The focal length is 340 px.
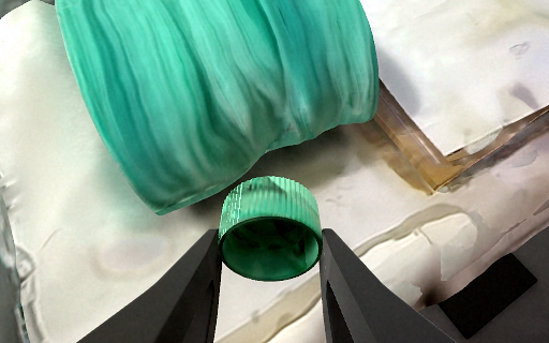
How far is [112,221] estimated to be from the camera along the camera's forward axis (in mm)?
151

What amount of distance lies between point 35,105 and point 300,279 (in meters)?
0.18

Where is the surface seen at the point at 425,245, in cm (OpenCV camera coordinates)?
(7.1, 3.5, 15.9)

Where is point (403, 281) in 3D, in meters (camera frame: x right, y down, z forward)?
(0.060, 0.051, 0.156)

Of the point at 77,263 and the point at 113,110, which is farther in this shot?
the point at 77,263

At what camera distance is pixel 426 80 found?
7.39 inches

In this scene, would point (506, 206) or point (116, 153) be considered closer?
point (116, 153)

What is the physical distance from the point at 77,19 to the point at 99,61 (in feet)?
0.09

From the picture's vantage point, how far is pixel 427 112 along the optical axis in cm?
17.9

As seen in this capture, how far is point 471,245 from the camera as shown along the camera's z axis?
0.540ft

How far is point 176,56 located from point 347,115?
0.08 m

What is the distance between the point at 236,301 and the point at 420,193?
0.341ft

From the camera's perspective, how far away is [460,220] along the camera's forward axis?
6.52 inches

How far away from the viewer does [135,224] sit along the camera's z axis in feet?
0.51

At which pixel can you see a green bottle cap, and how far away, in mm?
[263,223], 114 mm

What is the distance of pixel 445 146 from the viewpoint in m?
0.17

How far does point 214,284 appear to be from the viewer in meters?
0.09

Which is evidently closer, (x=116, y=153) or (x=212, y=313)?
(x=212, y=313)
